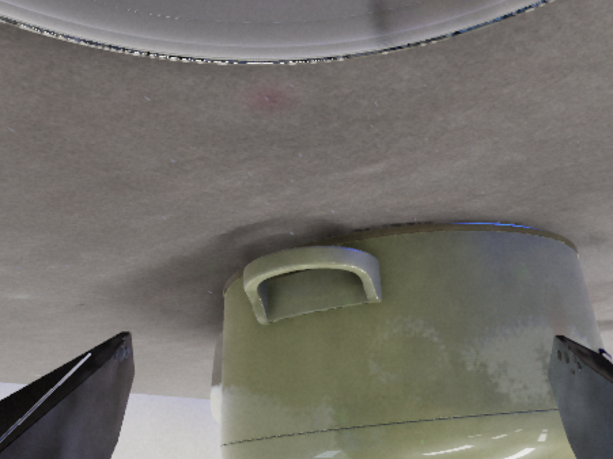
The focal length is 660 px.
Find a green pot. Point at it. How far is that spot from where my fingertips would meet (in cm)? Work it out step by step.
Where the fingertips would meet: at (345, 356), depth: about 13.9 cm
Green pot: at (438, 322), depth: about 32.8 cm
Forward = object depth - fingertip depth = 32.8 - 13.9 = 18.9 cm
Right of the fingertips: about 4.8 cm
Down from the fingertips: about 1.9 cm
Distance = sqrt(forward^2 + right^2 + down^2) = sqrt(18.9^2 + 4.8^2 + 1.9^2) = 19.6 cm
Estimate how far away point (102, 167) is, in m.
0.261
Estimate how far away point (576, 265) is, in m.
0.397
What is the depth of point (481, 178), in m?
0.304
